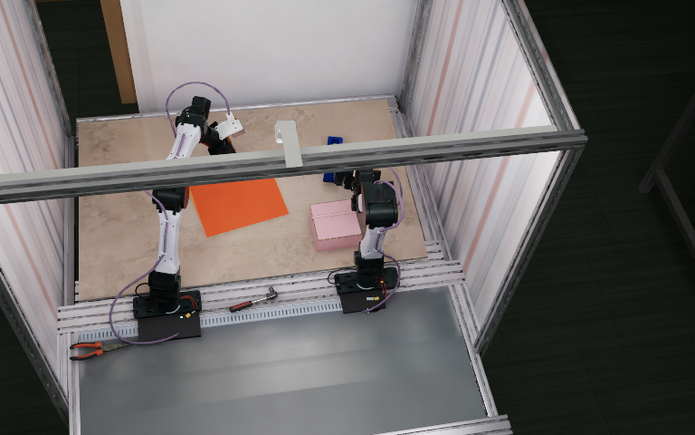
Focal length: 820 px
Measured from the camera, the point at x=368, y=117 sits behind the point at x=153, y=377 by sixty-four centimetres.
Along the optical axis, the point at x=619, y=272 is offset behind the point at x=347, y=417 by one hundred thirty-one centimetres.
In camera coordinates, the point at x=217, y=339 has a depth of two hundred forty-three centimetres.
